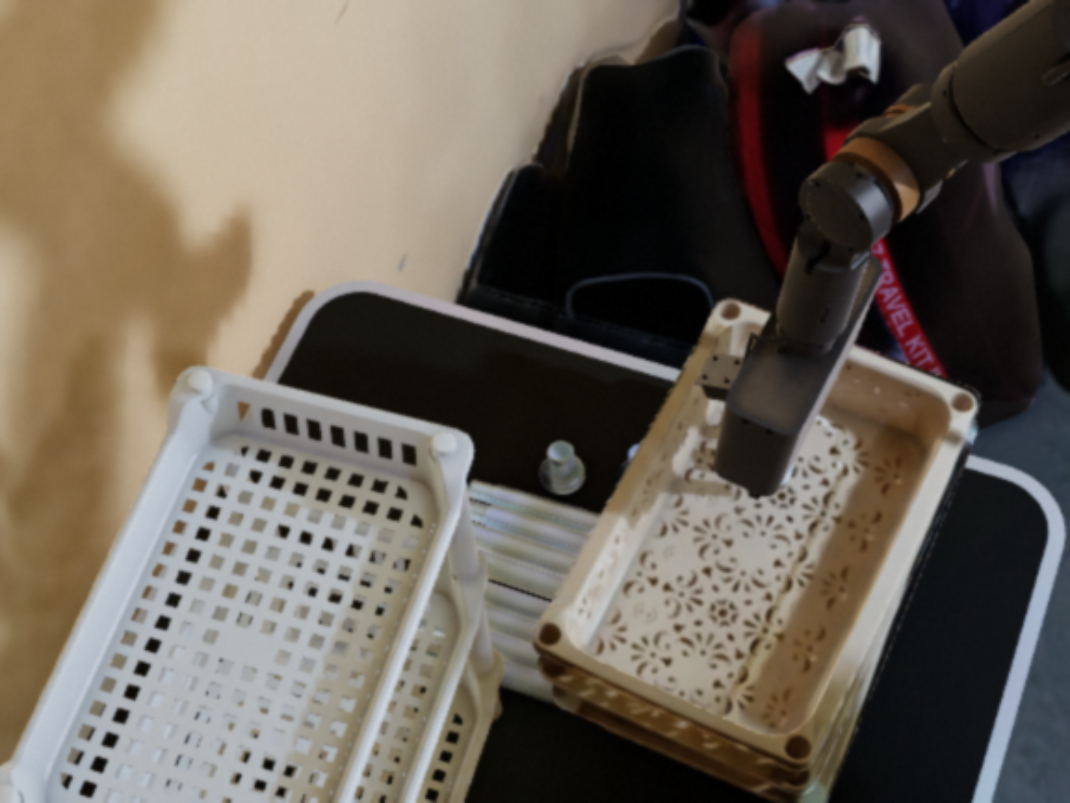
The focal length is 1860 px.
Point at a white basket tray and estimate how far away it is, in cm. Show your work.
Pixel: (195, 426)
Endpoints: (100, 572), (396, 683)
Size in the image = sqrt((396 - 100)^2 + (683 - 572)^2) = 316 px
Real size: about 17.5 cm
Depth = focal length * real size / size in the image = 1860 * 17.5 / 316 = 103.0 cm
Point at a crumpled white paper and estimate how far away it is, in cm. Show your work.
Pixel: (835, 67)
Endpoints: (805, 89), (882, 43)
Size in the image = sqrt((882 - 805)^2 + (89 - 43)^2) = 90 px
Real size: about 9.1 cm
Depth = focal length * real size / size in the image = 1860 * 9.1 / 90 = 188.1 cm
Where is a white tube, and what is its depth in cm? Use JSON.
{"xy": [582, 519], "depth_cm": 134.4}
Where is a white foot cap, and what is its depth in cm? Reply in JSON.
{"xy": [554, 476], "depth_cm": 137.2}
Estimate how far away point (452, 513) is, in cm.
98.9
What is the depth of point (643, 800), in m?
1.246
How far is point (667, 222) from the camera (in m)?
1.866
